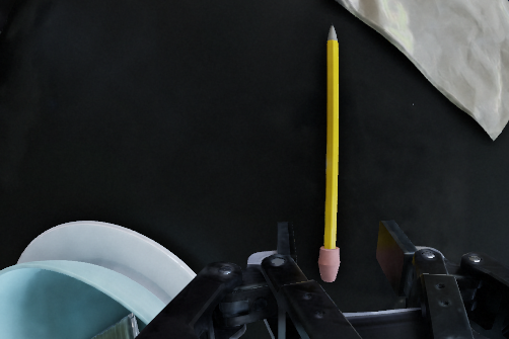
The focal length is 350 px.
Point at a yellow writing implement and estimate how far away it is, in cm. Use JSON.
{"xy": [329, 258], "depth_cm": 20.7}
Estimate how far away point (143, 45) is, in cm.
21.0
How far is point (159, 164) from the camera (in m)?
0.21
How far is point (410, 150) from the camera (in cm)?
21.7
